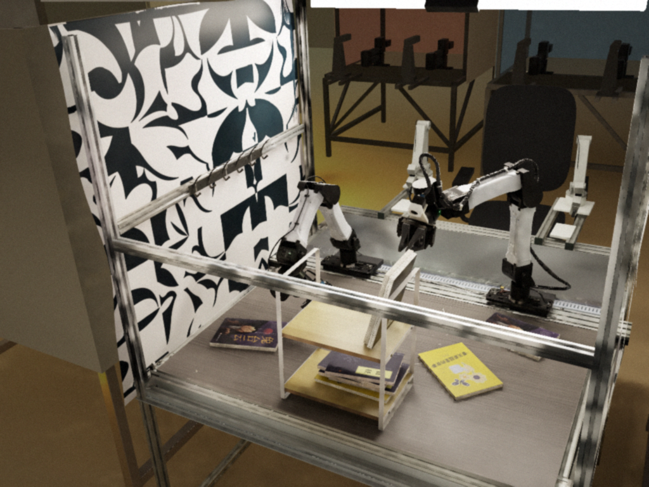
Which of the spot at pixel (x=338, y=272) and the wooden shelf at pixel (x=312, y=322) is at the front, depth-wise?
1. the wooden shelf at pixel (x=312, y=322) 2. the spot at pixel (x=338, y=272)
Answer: 1
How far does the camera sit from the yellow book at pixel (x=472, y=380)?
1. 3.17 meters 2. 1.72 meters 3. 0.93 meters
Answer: 2
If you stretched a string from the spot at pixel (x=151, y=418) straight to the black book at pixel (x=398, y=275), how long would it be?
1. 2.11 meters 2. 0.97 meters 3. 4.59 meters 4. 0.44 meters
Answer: 2
